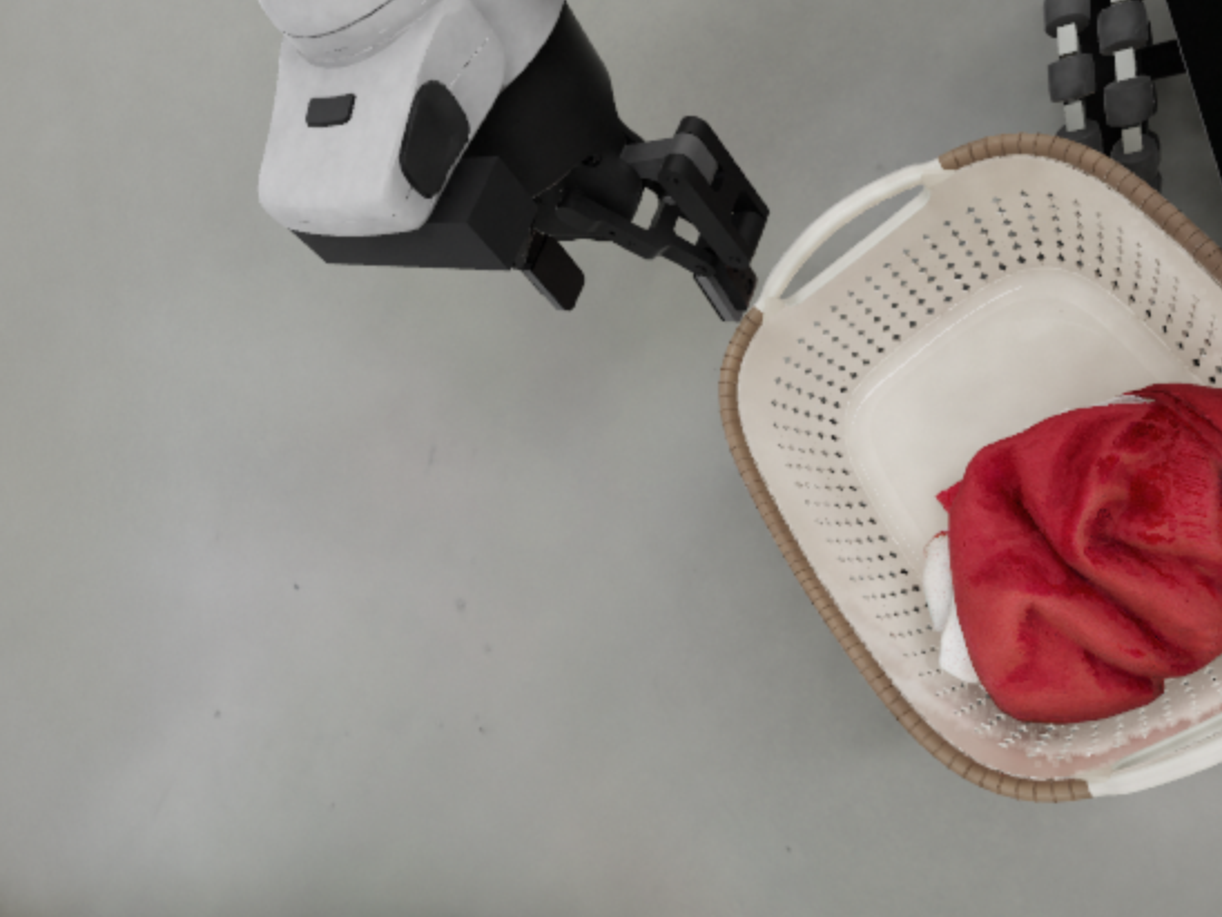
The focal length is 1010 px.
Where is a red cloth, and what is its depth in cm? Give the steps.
Pixel: (1218, 541)
Endpoints: (1092, 406), (1182, 676)
Size in the image = √((1182 − 1092)² + (676 − 406)²) = 285 px
Actual size ≈ 14.2 cm
Distance from the camera = focal length × actual size / size in the image = 1010 × 14.2 / 285 = 50.3 cm
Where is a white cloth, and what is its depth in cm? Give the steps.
Pixel: (937, 601)
Endpoints: (930, 538), (962, 680)
Size in the image = √((962 − 930)² + (680 − 538)²) = 146 px
Actual size ≈ 8.3 cm
Distance from the camera = focal length × actual size / size in the image = 1010 × 8.3 / 146 = 57.4 cm
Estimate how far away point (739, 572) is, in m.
0.706
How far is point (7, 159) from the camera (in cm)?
132.0
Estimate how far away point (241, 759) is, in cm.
96.5
